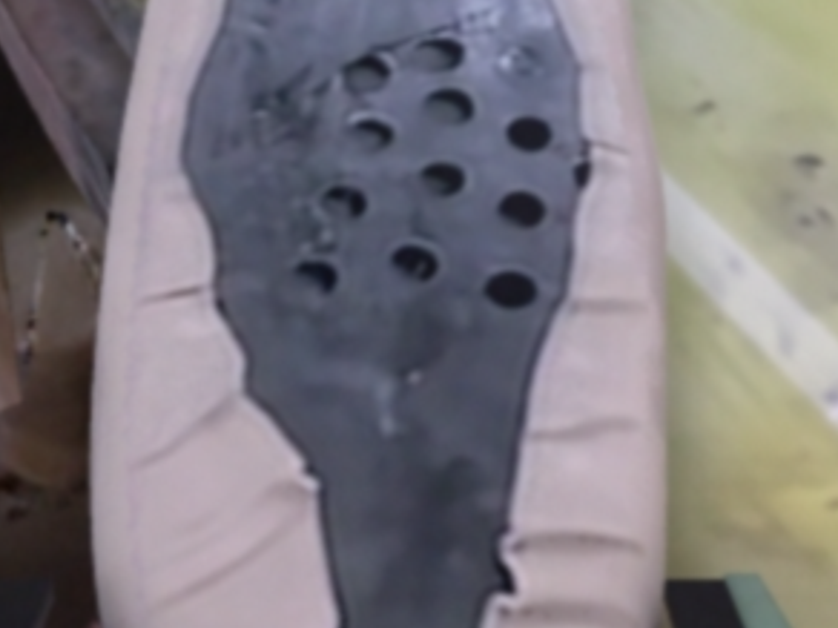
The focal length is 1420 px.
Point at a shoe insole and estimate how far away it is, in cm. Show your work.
Position in the image: (268, 405)
Edges: (101, 296), (665, 296)
Apparent span = 665 − 101 = 564 px
Real span ≈ 8.3 cm
Distance from the camera = focal length × real span ÷ apparent span = 1420 × 8.3 ÷ 564 = 20.9 cm
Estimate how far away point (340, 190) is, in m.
0.222
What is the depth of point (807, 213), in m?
0.249
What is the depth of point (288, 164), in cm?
22.6
